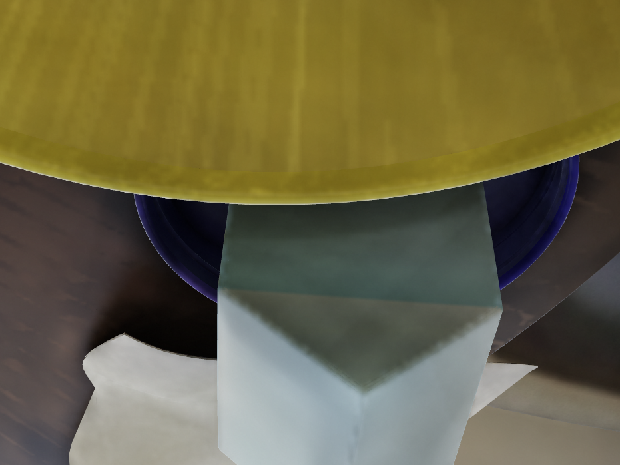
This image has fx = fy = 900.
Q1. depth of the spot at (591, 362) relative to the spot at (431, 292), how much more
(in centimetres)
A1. Around 64.2 centimetres.

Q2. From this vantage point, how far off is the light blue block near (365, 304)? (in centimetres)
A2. Around 14.9 centimetres.

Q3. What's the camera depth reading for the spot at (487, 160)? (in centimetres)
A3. Around 11.7 centimetres.

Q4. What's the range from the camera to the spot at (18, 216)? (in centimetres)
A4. Around 21.6 centimetres.

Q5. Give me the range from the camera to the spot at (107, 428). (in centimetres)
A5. Around 27.7 centimetres.

